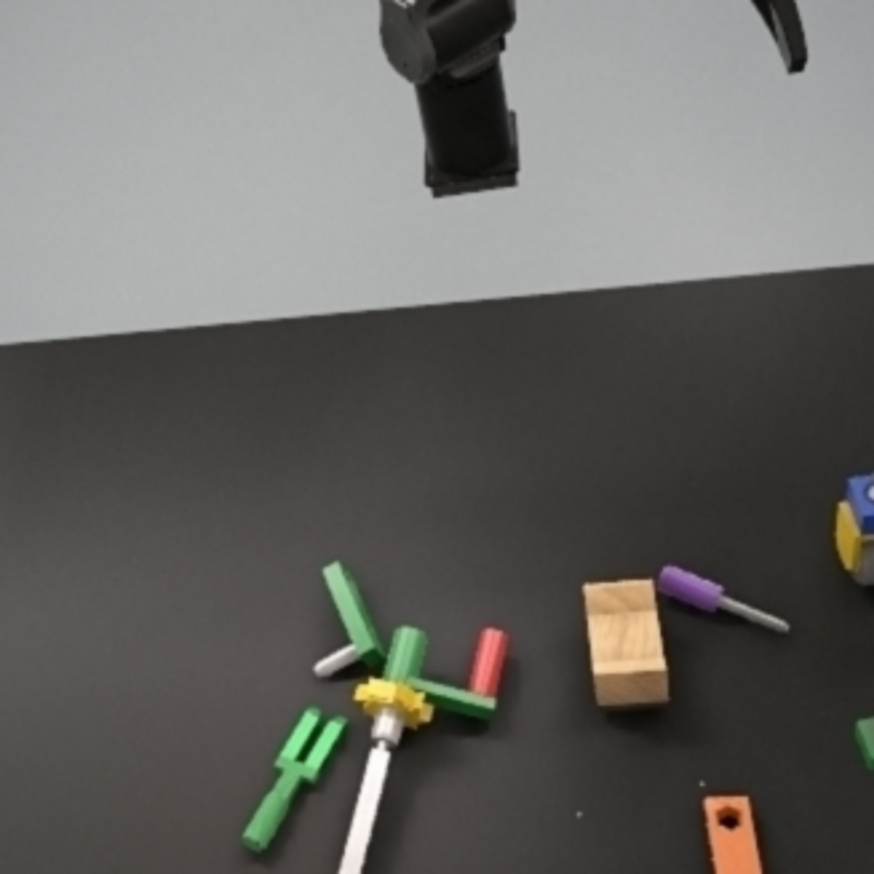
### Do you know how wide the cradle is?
3.5 cm

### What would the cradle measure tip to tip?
6.5 cm

